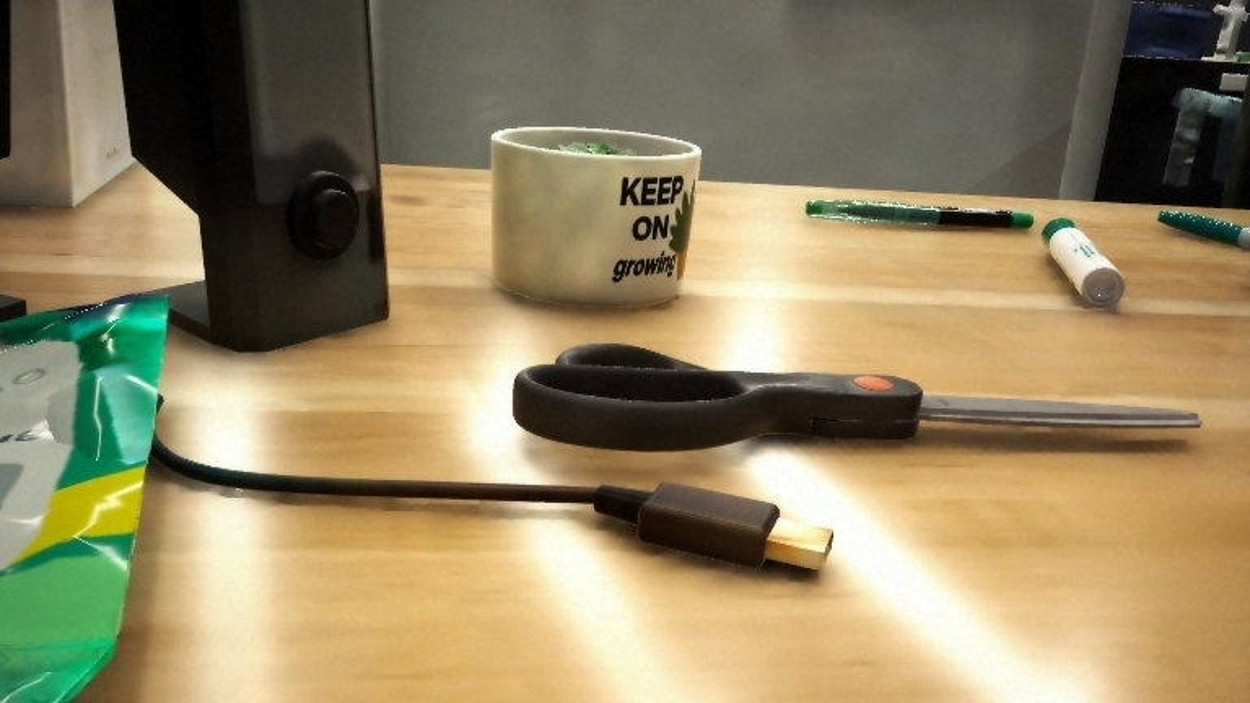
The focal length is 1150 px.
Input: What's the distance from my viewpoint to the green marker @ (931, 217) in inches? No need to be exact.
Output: 25 inches
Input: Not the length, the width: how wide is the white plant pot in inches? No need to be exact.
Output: 3 inches
